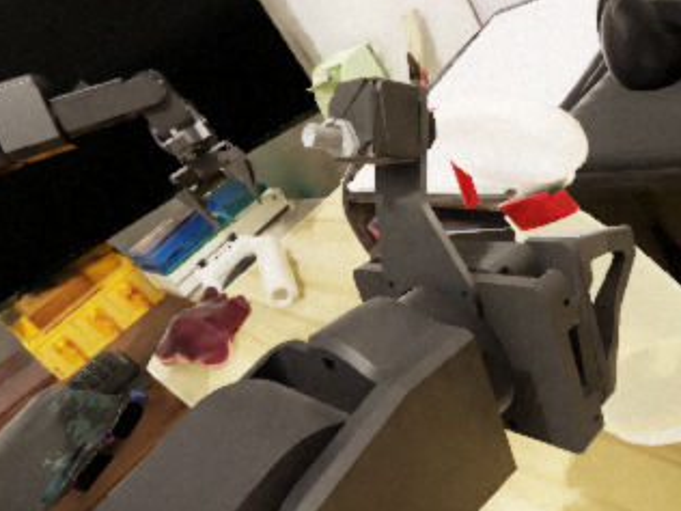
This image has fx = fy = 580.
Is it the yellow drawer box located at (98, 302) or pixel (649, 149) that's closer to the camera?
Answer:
pixel (649, 149)
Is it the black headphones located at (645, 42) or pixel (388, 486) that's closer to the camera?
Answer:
pixel (388, 486)
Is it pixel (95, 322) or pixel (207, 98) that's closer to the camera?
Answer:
pixel (207, 98)
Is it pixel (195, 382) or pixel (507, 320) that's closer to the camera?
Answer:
pixel (507, 320)
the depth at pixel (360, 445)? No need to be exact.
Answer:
around 6 in
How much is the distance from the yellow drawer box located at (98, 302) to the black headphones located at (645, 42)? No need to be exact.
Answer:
around 45 in
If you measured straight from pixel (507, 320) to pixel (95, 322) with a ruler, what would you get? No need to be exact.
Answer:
around 47 in
